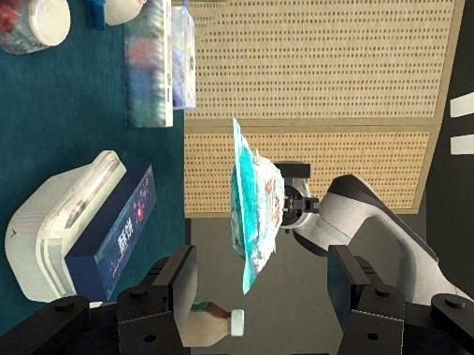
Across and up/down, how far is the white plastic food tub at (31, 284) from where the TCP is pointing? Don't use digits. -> twenty-three centimetres to the left, eleven centimetres down
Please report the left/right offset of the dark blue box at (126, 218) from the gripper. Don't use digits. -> fifteen centimetres to the left
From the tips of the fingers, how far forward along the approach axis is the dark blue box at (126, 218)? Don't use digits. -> twenty-four centimetres
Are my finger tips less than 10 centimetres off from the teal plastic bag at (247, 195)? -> no
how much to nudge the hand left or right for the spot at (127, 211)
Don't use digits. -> fifteen centimetres to the left
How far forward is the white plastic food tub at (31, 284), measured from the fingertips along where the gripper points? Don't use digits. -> twenty-one centimetres
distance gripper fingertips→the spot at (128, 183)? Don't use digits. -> thirty-two centimetres
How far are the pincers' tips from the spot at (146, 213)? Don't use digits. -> thirty-four centimetres
